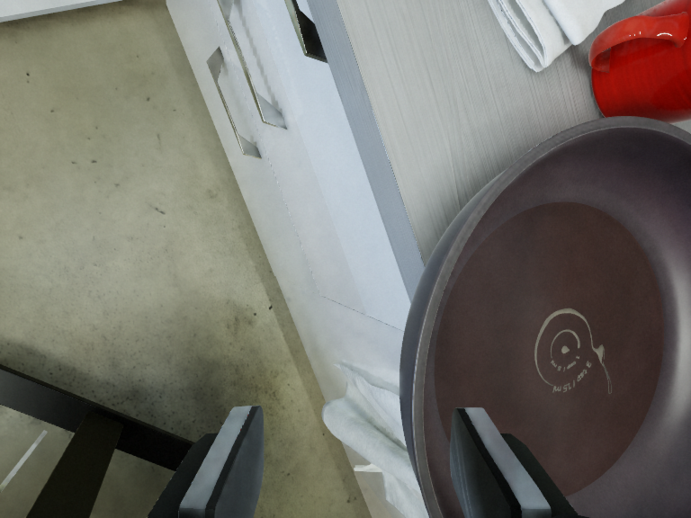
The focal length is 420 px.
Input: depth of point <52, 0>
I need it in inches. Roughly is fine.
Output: 34 inches.
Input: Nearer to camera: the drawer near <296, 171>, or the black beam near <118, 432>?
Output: The drawer.
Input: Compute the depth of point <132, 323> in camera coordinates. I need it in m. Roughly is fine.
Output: 1.05 metres.
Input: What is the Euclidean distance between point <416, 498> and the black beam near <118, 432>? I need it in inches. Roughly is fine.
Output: 27 inches.
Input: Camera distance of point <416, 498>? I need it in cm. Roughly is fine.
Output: 65 centimetres.
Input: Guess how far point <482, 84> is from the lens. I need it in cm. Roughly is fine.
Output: 28 centimetres.
